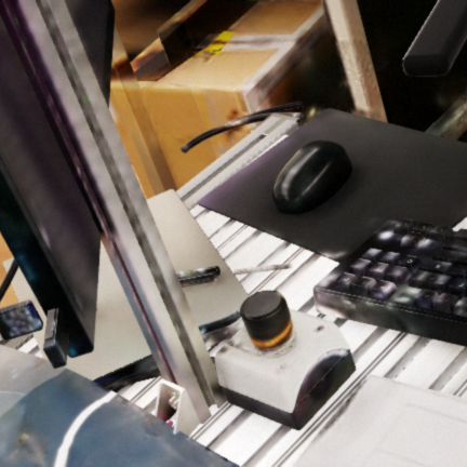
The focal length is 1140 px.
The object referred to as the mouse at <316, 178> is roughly 9.1 cm long.
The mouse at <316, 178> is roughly 5.7 cm across.
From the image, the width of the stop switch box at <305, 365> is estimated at 9.1 cm.
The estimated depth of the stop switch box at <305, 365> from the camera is 84.2 cm.
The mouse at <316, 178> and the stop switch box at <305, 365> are 28.0 cm apart.
